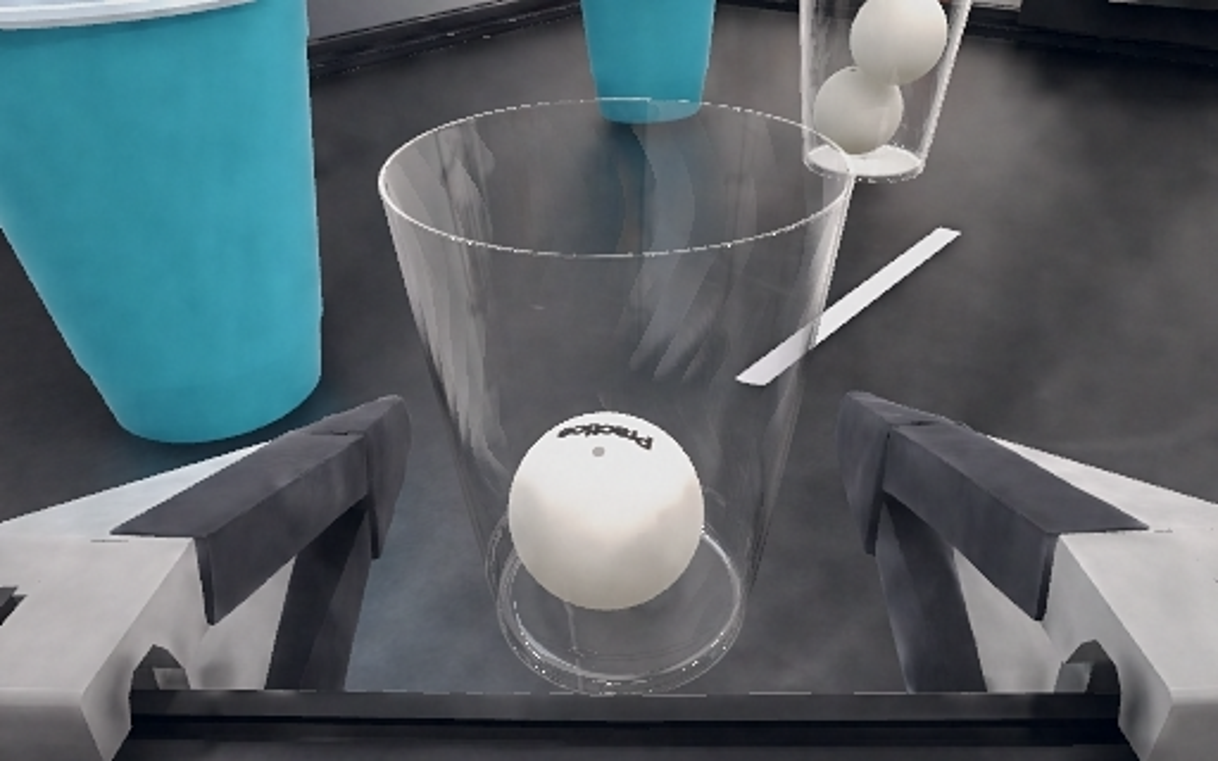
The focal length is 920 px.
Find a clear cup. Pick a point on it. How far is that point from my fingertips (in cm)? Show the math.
Where the fingertips would meet: pixel (623, 408), depth ≈ 16.8 cm
Clear cup: pixel (638, 474), depth ≈ 14.0 cm
Ahead = object depth - fingertip depth = 14.0 - 16.8 = -2.8 cm
Right of the fingertips ≈ 0.2 cm
Down from the fingertips ≈ 0.9 cm
Distance = sqrt(ahead^2 + right^2 + down^2) = sqrt((-2.8)^2 + 0.2^2 + 0.9^2) = 2.9 cm
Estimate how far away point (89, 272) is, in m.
0.212
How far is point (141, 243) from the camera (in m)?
0.208
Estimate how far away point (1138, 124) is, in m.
0.475
